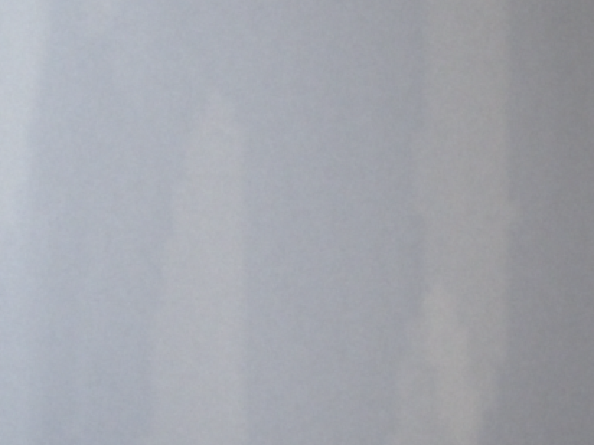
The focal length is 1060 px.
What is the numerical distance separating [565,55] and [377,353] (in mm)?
14

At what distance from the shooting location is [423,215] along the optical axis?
0.138 feet

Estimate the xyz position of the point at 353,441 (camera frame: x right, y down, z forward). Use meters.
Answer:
(0.002, 0.009, 0.044)

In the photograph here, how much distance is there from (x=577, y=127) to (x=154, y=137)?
17 mm

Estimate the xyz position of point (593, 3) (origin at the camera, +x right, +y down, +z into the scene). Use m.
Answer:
(0.012, -0.009, 0.043)

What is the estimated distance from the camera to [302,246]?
0.138 ft

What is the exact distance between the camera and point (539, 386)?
0.04m

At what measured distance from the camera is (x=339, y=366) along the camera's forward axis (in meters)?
0.04

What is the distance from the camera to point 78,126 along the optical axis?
43 mm

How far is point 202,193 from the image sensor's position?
42 mm

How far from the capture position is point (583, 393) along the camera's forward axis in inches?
1.81

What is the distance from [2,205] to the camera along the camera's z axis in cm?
4.5

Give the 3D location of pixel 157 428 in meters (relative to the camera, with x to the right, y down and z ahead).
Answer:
(-0.006, 0.009, 0.044)

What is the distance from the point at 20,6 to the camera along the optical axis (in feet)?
0.14
